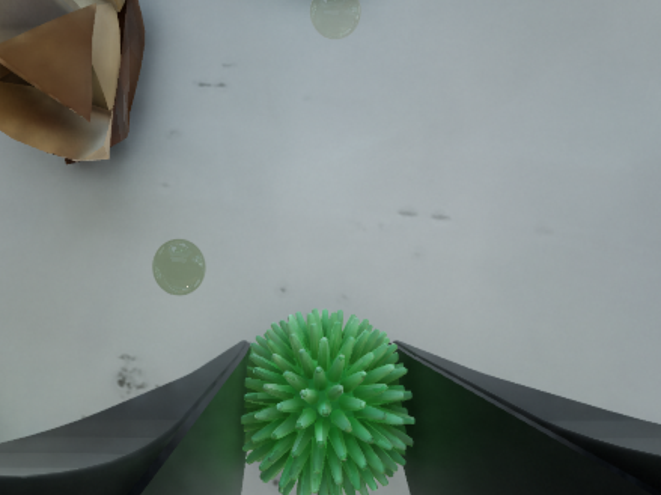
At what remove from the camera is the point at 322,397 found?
3.42 inches

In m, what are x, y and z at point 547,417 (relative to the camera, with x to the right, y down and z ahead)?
(0.023, 0.019, 0.051)

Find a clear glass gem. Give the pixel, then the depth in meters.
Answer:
[338, 0], 0.163 meters

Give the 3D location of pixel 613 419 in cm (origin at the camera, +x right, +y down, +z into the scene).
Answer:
(3.0, 1.9, 5.2)

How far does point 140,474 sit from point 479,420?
0.045 m

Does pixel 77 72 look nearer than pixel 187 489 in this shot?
No

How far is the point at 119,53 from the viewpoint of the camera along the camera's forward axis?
13.9 cm

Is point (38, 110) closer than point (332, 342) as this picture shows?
No

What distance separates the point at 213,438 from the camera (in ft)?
0.190

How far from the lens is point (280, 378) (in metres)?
0.089

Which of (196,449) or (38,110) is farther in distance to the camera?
(38,110)

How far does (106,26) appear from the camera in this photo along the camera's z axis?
0.131m

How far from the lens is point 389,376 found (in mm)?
92

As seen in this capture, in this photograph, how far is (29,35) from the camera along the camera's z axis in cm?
9.4

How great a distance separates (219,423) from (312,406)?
28 mm

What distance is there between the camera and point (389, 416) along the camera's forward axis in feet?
0.282

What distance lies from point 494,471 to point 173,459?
40mm

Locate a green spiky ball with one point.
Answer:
[309,431]

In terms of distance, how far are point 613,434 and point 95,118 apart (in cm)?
14.0
